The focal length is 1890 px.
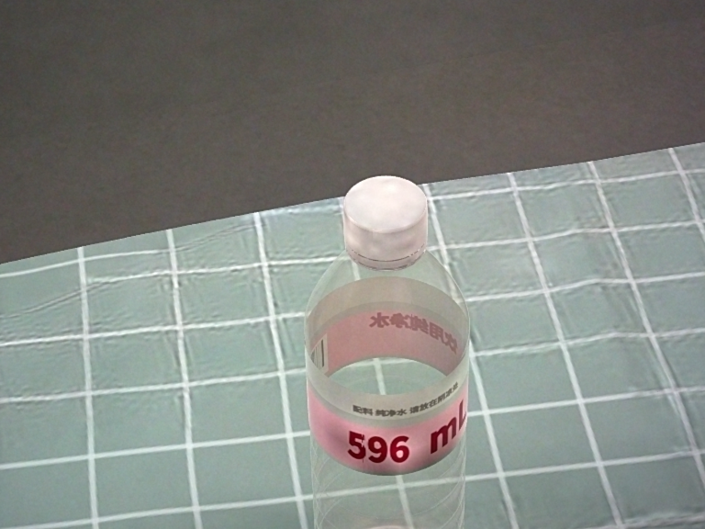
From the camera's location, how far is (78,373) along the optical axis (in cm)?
94.0

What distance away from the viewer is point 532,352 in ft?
3.10

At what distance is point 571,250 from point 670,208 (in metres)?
0.06

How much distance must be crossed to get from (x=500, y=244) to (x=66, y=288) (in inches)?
9.01

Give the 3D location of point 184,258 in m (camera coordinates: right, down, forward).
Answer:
(-0.089, -0.003, 0.998)

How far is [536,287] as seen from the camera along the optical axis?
977 millimetres

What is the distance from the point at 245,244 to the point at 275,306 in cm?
5.0

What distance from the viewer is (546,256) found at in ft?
3.26

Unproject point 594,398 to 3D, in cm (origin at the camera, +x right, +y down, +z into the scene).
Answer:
(11.8, 6.5, 92.1)

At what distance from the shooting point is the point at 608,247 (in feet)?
3.27

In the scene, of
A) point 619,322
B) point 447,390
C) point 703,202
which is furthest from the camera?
point 703,202

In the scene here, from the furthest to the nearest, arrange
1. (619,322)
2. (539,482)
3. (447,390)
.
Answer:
1. (619,322)
2. (539,482)
3. (447,390)

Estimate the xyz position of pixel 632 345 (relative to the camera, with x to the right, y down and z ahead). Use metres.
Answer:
(0.140, 0.041, 0.946)

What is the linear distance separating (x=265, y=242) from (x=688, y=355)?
0.23 m

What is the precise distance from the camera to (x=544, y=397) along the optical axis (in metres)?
0.92

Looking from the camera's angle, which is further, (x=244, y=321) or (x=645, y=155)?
(x=645, y=155)

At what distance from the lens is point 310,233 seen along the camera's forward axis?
3.315ft

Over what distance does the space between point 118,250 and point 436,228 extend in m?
0.17

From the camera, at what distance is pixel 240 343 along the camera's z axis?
953 millimetres

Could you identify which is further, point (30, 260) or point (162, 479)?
point (30, 260)

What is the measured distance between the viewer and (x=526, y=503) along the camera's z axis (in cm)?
87.4

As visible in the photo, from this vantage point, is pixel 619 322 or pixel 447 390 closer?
pixel 447 390

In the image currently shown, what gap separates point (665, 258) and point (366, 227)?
0.35m
